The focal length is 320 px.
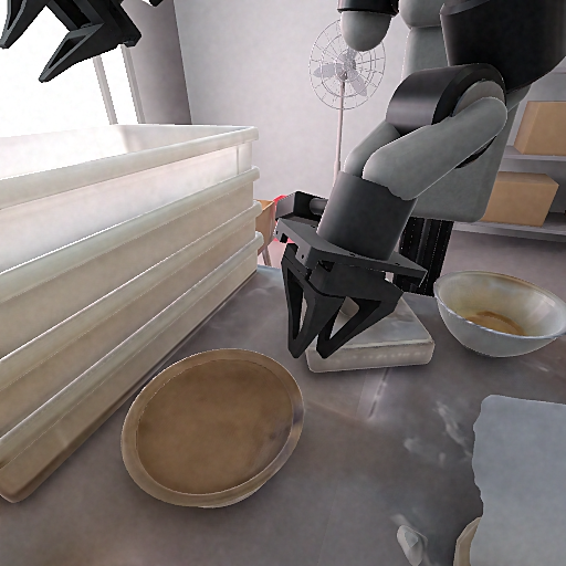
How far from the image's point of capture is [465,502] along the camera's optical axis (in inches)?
10.43

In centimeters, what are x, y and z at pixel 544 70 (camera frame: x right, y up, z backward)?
(15.5, 12.7, -19.1)

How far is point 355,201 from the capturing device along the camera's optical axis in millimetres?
203

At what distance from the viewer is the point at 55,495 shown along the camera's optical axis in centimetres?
27.4

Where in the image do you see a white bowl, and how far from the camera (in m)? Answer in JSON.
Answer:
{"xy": [479, 284], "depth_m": 0.454}

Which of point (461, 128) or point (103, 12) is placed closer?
point (461, 128)

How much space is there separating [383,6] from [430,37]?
0.09 metres

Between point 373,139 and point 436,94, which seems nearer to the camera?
point 436,94

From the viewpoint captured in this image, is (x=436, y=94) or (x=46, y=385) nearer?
(x=436, y=94)

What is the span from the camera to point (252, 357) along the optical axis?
0.34 metres

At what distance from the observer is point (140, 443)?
26.4 cm

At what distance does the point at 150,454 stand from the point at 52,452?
0.328ft

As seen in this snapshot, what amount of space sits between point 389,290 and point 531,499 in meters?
0.15

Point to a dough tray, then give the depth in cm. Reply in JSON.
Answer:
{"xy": [21, 398], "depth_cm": 24.9}

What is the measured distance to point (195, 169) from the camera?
38.1 cm

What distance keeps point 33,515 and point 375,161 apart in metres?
0.38

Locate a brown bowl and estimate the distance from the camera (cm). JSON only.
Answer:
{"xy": [254, 356], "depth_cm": 33.5}

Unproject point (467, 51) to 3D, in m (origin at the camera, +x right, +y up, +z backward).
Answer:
(0.113, 0.142, -0.197)

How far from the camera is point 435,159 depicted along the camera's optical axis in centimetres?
18.7

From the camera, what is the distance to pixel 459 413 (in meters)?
0.34
